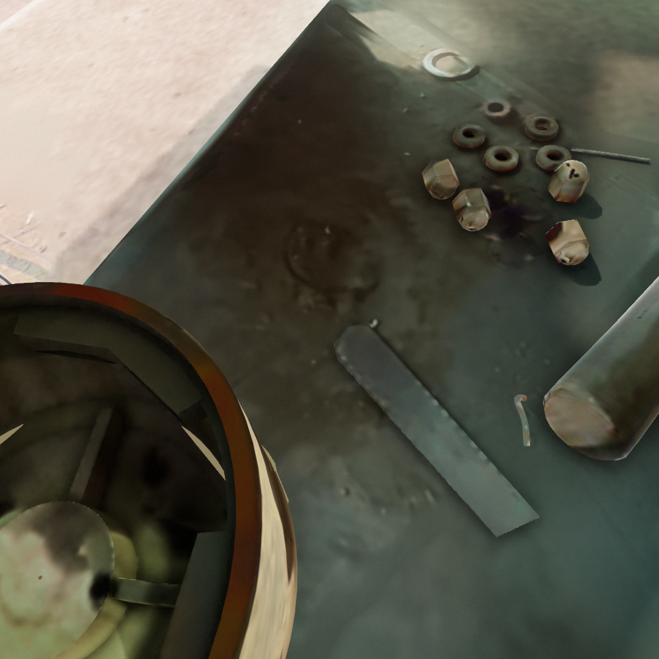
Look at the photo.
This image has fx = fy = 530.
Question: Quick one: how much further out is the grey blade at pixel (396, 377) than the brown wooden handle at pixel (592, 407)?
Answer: 5.0 cm

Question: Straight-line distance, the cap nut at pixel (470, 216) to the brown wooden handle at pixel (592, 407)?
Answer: 12.4 cm

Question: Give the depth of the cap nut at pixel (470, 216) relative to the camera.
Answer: 28.1 cm

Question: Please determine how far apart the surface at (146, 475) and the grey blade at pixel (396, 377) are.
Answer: 12.1 cm

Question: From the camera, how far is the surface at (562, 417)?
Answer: 21.7 cm

